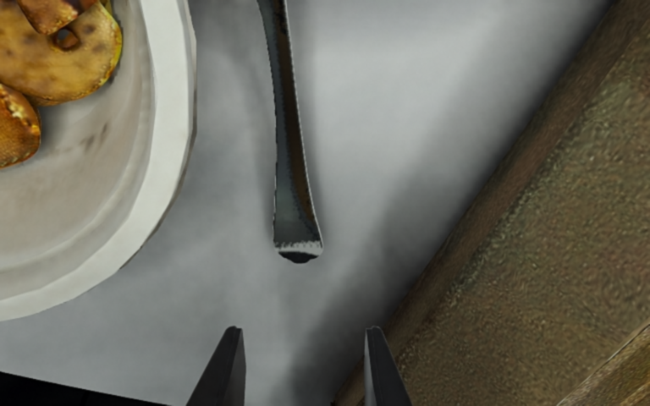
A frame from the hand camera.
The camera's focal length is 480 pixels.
What depth does the camera see the metal utensil seen at column 298, row 231 at? Use a full sentence.
The range from the camera to the metal utensil seen at column 298, row 231 is 7.0 inches.
What depth does the camera see the point at column 445, row 395 at? Use a full sentence.
The point at column 445, row 395 sits 5.9 inches from the camera.
So how far away from us is the point at column 43, row 124 in this picture? Use a full sentence.
Along the camera's viewing axis, the point at column 43, row 124 is 6.2 inches out.
